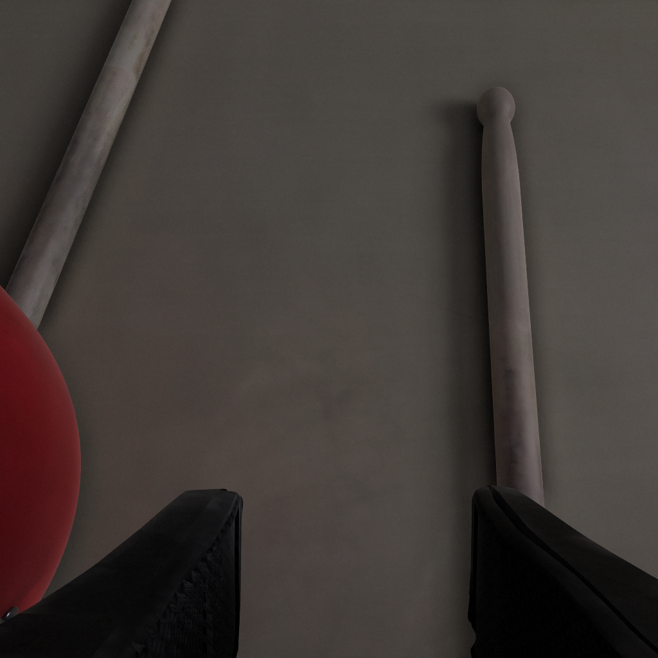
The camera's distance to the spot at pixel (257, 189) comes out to 27 cm.
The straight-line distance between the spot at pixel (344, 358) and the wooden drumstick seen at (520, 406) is 6 cm.
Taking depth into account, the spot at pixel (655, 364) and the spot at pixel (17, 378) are 21 cm apart.
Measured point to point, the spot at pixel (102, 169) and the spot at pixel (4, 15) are 9 cm apart.
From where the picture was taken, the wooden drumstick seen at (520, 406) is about 23 cm away.
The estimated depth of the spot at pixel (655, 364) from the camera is 25 cm.
